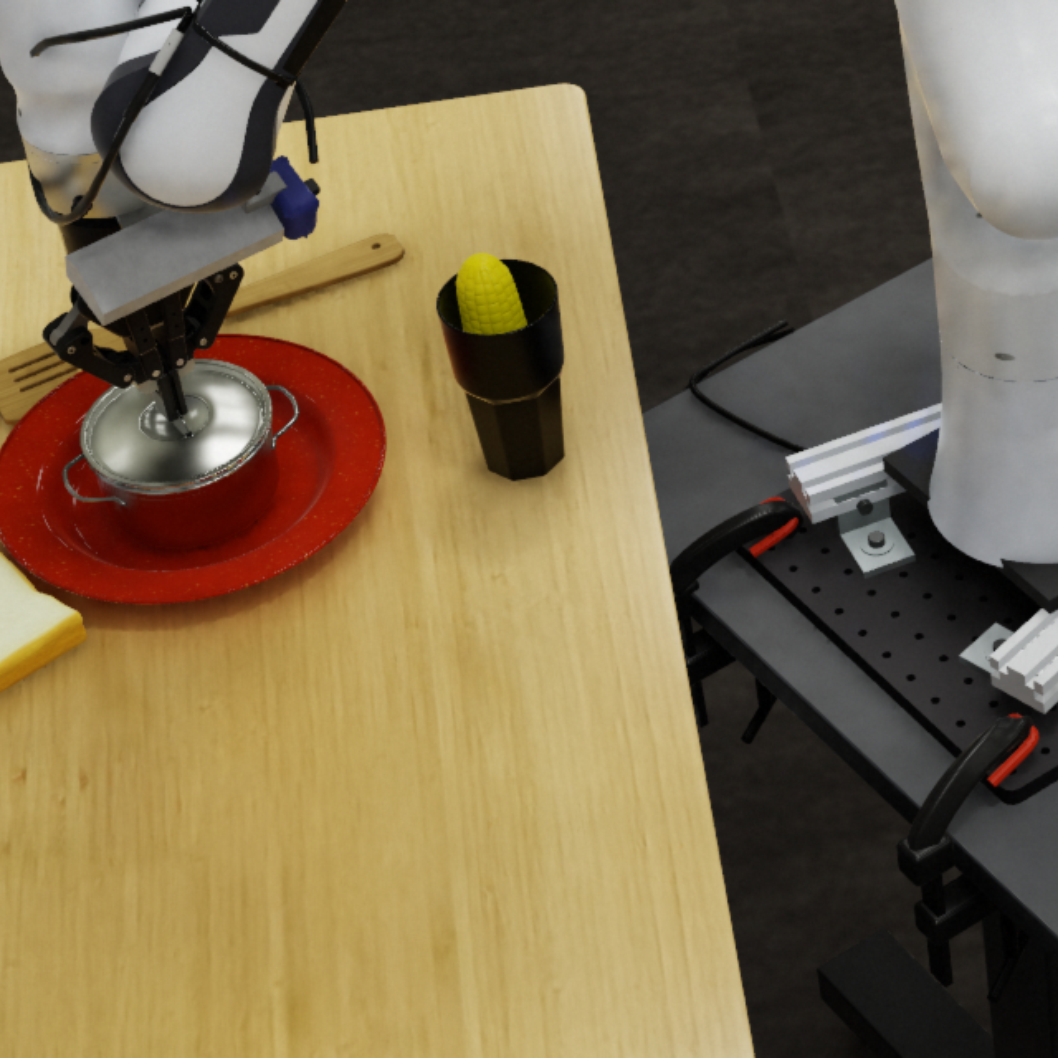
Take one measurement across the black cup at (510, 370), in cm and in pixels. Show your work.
Physical size ≈ 6.7 cm
Endpoints: (458, 384), (563, 357)
Apparent size = √((563 - 458)² + (384 - 357)²) = 108 px
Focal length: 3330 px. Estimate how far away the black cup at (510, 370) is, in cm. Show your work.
Depth = focal length · physical size / apparent size = 3330 · 6.7 / 108 = 206.6 cm
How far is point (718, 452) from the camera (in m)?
2.261
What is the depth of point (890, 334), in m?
2.326
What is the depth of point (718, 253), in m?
3.615
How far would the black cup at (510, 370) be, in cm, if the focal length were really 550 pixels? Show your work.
Depth = focal length · physical size / apparent size = 550 · 6.7 / 108 = 34.1 cm
